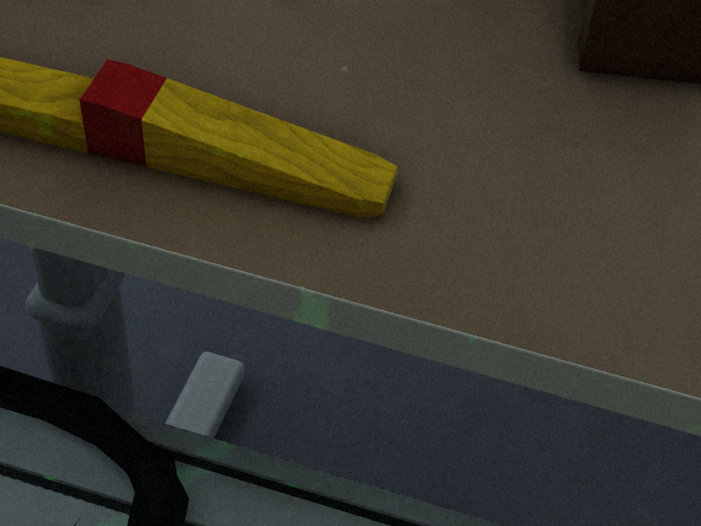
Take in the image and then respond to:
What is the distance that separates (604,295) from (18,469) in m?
0.257

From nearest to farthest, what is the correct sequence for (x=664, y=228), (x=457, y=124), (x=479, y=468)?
(x=664, y=228) < (x=457, y=124) < (x=479, y=468)

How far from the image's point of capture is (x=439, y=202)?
0.433 metres

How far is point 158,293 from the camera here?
158.1 cm

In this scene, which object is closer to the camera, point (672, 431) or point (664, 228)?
point (664, 228)

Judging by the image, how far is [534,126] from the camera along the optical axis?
0.463 m

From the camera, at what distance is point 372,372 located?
1.511 metres

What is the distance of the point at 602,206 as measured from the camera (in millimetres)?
436

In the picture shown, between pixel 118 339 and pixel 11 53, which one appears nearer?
pixel 11 53

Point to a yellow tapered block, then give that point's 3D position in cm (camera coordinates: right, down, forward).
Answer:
(231,140), at (-4.1, -4.3, 42.4)

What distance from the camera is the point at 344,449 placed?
1434 millimetres

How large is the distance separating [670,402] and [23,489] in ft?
0.874

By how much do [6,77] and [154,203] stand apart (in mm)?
76

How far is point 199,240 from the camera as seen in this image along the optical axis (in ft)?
1.364

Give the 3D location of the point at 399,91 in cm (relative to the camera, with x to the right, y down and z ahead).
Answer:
(1.9, -6.6, 47.3)

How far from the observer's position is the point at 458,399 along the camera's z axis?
149.0 cm

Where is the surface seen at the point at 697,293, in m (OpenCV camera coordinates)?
(0.116, 0.010, 0.410)
